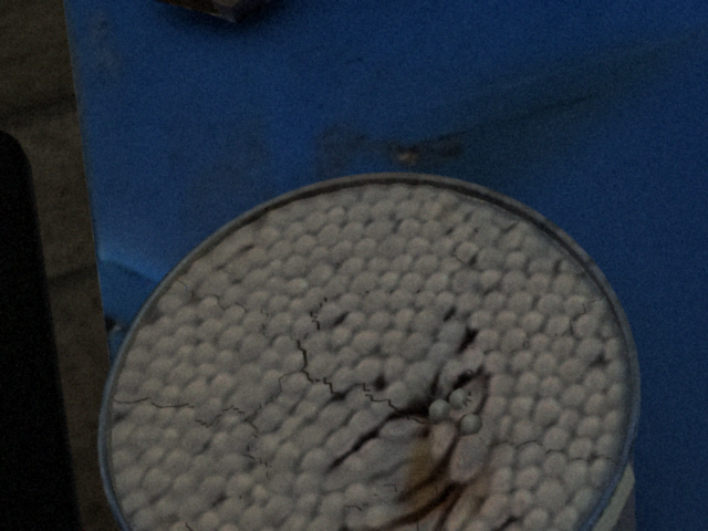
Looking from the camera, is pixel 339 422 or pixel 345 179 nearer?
pixel 339 422

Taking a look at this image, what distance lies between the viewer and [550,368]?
1.220 feet

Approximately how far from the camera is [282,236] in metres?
0.399

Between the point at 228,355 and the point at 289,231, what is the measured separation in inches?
1.13

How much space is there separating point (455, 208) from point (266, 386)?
0.050 m

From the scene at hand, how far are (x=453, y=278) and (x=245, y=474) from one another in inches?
2.09

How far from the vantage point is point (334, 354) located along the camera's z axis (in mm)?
381

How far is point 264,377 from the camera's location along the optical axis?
381mm

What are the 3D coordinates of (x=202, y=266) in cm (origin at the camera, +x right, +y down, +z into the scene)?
(-2.9, 0.0, 39.7)

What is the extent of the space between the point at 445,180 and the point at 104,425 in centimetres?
7.9

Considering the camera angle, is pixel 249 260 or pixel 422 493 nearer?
pixel 422 493

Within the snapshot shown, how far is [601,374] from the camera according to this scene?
36.9 centimetres

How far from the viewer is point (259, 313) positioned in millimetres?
389

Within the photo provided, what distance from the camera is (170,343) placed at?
1.277 ft

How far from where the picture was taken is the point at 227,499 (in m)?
0.369

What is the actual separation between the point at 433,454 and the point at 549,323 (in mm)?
32

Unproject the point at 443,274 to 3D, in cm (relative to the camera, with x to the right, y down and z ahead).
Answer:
(1.6, 0.2, 38.6)

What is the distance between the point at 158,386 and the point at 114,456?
0.015m

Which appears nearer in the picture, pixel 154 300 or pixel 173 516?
pixel 173 516

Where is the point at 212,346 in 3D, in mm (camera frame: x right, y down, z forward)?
(-26, 15, 387)

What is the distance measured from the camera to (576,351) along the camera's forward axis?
37.3 centimetres
